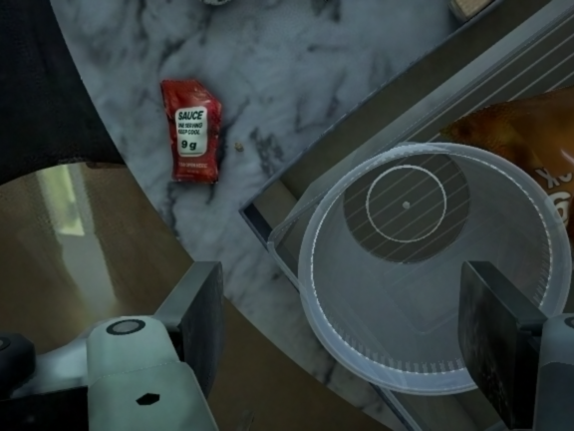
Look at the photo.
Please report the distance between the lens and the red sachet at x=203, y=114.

~362 millimetres

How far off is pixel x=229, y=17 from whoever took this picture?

~352 millimetres

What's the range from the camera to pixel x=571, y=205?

~289 millimetres

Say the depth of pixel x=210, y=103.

~361 millimetres

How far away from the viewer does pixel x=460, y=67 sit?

~337 millimetres

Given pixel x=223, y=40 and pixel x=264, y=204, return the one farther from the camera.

pixel x=223, y=40

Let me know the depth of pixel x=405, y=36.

~340 millimetres

